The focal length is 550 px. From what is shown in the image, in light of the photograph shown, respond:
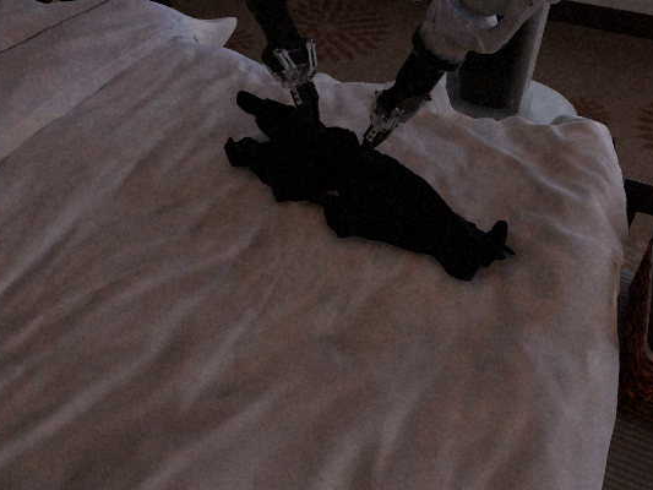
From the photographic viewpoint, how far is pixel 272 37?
0.798 m

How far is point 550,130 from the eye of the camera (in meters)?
1.010

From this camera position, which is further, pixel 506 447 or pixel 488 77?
pixel 488 77

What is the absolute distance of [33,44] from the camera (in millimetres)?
1136

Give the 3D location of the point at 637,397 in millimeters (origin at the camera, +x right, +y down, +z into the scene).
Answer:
(455, 223, 816)

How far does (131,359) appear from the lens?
2.422 ft

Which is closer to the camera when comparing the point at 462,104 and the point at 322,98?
the point at 322,98

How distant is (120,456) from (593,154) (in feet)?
2.815

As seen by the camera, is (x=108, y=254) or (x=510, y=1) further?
(x=108, y=254)

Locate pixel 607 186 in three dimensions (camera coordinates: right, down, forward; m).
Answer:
(0.454, -0.094, 0.904)

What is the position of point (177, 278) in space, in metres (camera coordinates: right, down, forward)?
(-0.226, 0.051, 0.833)

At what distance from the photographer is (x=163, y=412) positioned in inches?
26.99

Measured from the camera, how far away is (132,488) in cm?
61.5

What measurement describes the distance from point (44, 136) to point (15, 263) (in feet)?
1.049

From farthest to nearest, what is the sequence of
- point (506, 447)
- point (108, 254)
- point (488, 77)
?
1. point (488, 77)
2. point (108, 254)
3. point (506, 447)

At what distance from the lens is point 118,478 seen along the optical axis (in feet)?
2.067

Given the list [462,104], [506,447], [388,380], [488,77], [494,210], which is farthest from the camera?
[462,104]

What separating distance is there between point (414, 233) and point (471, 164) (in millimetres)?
224

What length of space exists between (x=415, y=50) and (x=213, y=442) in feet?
1.697

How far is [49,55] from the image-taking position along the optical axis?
3.624ft

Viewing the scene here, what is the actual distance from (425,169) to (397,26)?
69.87 inches

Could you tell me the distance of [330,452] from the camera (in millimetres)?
645

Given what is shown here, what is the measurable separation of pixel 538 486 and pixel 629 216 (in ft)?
1.908
